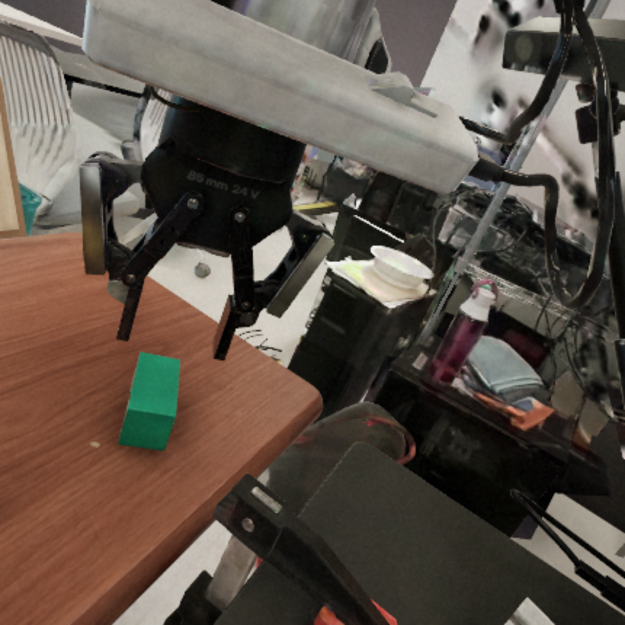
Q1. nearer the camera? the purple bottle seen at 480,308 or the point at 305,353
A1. The purple bottle seen at 480,308

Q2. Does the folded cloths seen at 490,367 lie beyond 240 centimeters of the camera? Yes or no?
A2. No

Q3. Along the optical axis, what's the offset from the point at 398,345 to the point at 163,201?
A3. -133 centimeters

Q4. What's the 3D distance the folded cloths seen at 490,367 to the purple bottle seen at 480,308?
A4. 20 centimeters

